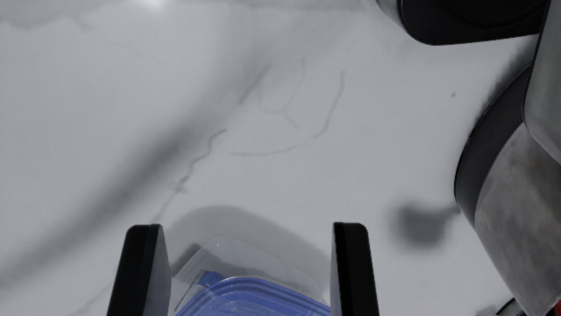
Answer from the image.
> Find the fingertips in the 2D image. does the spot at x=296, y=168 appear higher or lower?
higher
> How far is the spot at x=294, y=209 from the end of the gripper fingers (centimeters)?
37.3cm
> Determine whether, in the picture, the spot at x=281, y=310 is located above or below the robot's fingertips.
below
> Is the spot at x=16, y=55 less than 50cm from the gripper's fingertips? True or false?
true
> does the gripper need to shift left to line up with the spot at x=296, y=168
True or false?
false
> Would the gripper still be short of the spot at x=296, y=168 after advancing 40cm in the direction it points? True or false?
false
